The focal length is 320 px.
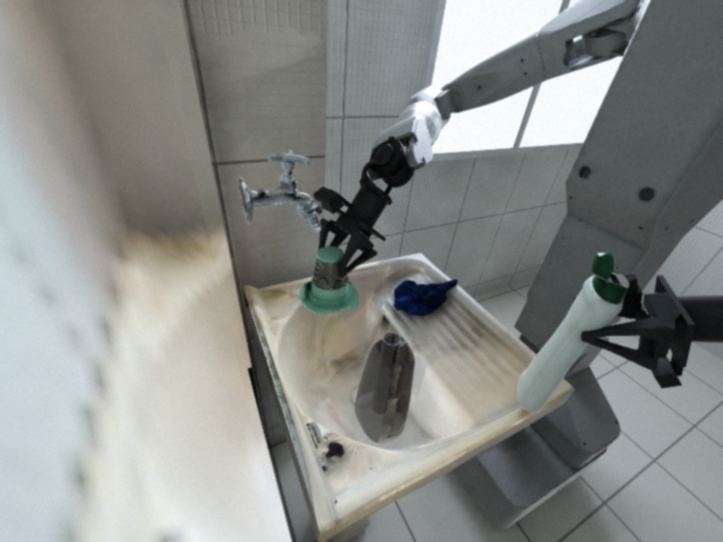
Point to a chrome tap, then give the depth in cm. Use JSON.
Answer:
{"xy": [281, 191], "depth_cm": 39.7}

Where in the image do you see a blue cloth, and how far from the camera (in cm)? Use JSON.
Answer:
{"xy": [427, 298], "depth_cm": 79.6}

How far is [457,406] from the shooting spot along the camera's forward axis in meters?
0.64

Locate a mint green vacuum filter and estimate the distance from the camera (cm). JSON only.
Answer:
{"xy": [333, 297], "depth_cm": 58.6}

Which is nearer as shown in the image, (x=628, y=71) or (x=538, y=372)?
(x=538, y=372)

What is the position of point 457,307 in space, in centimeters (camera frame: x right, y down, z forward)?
(24.6, 9.3, 81.7)

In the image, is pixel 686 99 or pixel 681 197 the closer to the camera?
pixel 686 99

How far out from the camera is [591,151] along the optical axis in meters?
0.65

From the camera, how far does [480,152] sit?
4.855 ft

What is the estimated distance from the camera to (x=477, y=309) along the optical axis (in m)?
0.78

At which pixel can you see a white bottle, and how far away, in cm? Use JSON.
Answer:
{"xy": [564, 347], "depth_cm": 45.2}

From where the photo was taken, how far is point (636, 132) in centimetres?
57.4

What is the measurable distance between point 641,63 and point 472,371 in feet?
2.09

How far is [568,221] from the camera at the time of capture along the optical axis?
30.56 inches

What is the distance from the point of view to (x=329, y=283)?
1.890 feet

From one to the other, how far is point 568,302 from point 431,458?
575 mm

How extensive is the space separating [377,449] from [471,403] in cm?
23.2

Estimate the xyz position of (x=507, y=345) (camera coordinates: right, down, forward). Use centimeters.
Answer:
(32.4, 16.6, 70.9)

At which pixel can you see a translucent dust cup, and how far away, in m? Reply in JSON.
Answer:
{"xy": [388, 383], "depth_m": 0.588}

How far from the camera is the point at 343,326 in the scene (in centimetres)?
88.0

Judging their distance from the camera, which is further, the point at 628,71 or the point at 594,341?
the point at 628,71

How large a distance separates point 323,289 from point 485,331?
414mm
